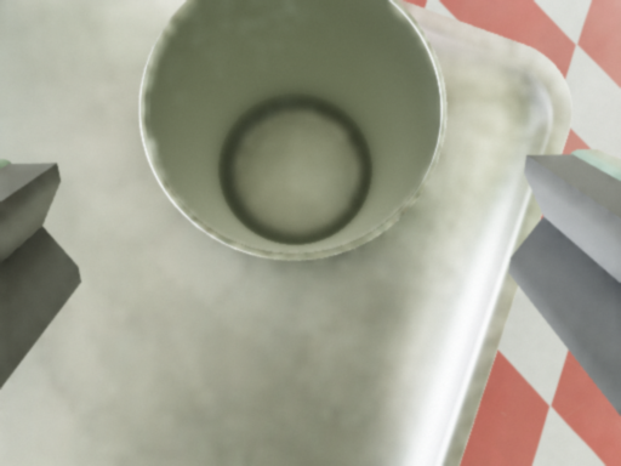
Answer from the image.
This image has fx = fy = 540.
[request] For the gripper to line up with the spot at x=153, y=403, what vertical move in the end effector's frame is needed?
1. down 0.09 m 2. up 0.09 m
[reply] 1.
[request] Which side would I find the spot at x=164, y=248 on relative to my fingers, left or right?
1. right 2. left
[reply] 2.
[request] Relative to my gripper, is the spot at x=153, y=403 on the left or the right?
1. left 2. right
[reply] 1.
[request] Side offset from my fingertips to the spot at x=571, y=7?
1. left 0.16 m 2. right 0.16 m
[reply] 2.
[request] Give the along-axis distance from the fingertip plane to the spot at x=164, y=248.
1. 0.08 m 2. 0.25 m 3. 0.04 m 4. 0.14 m
[reply] 1.
